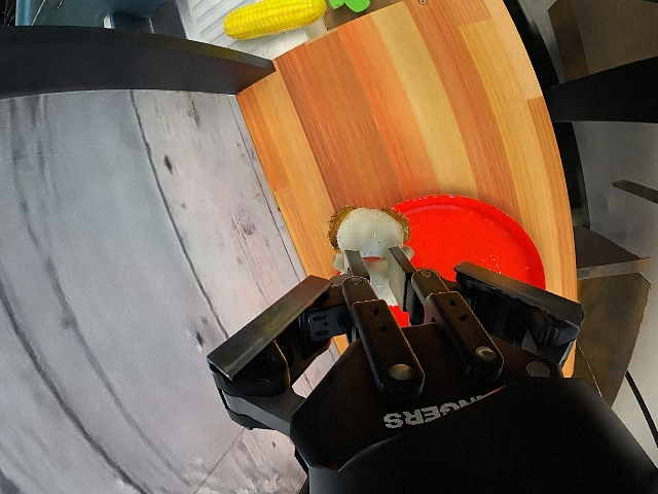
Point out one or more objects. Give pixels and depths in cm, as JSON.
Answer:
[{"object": "yellow corn toy", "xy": [238, 26], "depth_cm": 20.1}]

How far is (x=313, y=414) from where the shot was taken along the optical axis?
6.9 cm

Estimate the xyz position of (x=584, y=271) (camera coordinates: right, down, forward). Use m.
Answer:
(0.393, 0.037, 0.360)

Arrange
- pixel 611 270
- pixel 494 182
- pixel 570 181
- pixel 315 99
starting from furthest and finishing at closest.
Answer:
pixel 570 181 > pixel 611 270 > pixel 315 99 > pixel 494 182

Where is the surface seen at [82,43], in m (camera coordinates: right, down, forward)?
(-0.110, -0.091, 0.085)

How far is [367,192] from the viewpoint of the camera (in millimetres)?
249

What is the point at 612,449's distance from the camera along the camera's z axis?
0.024 metres

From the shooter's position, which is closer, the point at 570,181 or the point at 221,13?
the point at 221,13

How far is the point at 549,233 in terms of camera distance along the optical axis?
207mm

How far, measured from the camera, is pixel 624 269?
0.329m

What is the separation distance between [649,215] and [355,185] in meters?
0.960

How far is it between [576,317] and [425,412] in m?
0.065

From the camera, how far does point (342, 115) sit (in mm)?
232

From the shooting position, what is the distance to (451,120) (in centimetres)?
20.7

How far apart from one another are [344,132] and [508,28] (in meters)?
0.160

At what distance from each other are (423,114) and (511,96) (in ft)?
0.237

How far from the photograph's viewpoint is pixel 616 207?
589 millimetres

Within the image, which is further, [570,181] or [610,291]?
[570,181]
